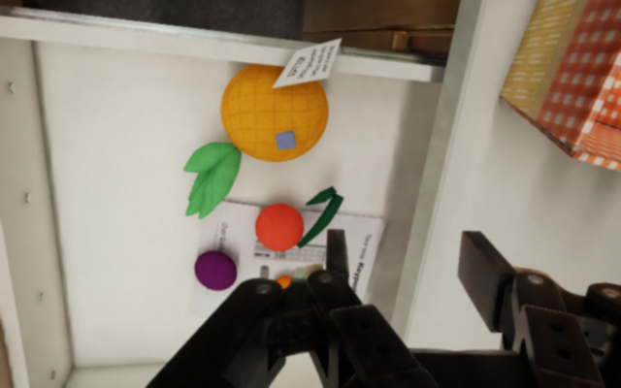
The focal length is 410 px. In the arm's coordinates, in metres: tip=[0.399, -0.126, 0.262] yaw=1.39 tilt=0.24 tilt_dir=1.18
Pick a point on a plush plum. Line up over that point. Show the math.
Plush plum: at (223, 274)
Where the gripper would land: (305, 137)
Offset right in the picture ≈ -0.081 m
Offset up in the picture ≈ -0.155 m
Picture right, in the arm's axes = (cos(yaw), sin(yaw)) = (cos(1.39), sin(1.39)) = (0.180, 0.984)
Picture up, in the arm's axes = (-sin(yaw), cos(yaw)) = (-0.984, 0.180)
Move = offset right × picture right + offset up × picture up = -0.081 × (0.180, 0.984) + (-0.155) × (-0.984, 0.180) = (0.138, -0.108) m
Target = tip + move = (0.399, -0.126) + (0.138, -0.108) = (0.537, -0.234) m
Length of the move = √(0.138² + (-0.108)²) = 0.175 m
Lined up to begin with (within 0.02 m)? 0.175 ≥ 0.02, so no
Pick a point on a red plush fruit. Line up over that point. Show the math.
Red plush fruit: at (287, 233)
Where the gripper would land: (305, 137)
Offset right in the picture ≈ -0.013 m
Offset up in the picture ≈ -0.106 m
Picture right, in the arm's axes = (cos(yaw), sin(yaw)) = (cos(1.39), sin(1.39)) = (0.180, 0.984)
Picture up, in the arm's axes = (-sin(yaw), cos(yaw)) = (-0.984, 0.180)
Move = offset right × picture right + offset up × picture up = -0.013 × (0.180, 0.984) + (-0.106) × (-0.984, 0.180) = (0.102, -0.032) m
Target = tip + move = (0.399, -0.126) + (0.102, -0.032) = (0.501, -0.158) m
Length of the move = √(0.102² + (-0.032)²) = 0.107 m
Lined up to begin with (within 0.02 m)? 0.107 ≥ 0.02, so no
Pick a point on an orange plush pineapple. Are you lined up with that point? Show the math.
Orange plush pineapple: at (283, 119)
Where the gripper would land: (305, 137)
Offset right in the picture ≈ -0.020 m
Offset up in the picture ≈ 0.019 m
Picture right, in the arm's axes = (cos(yaw), sin(yaw)) = (cos(1.39), sin(1.39)) = (0.180, 0.984)
Picture up, in the arm's axes = (-sin(yaw), cos(yaw)) = (-0.984, 0.180)
Move = offset right × picture right + offset up × picture up = -0.020 × (0.180, 0.984) + 0.019 × (-0.984, 0.180) = (-0.022, -0.016) m
Target = tip + move = (0.399, -0.126) + (-0.022, -0.016) = (0.377, -0.142) m
Length of the move = √((-0.022)² + (-0.016)²) = 0.027 m
Lined up (within 0.02 m)? 0.027 ≥ 0.02, so no
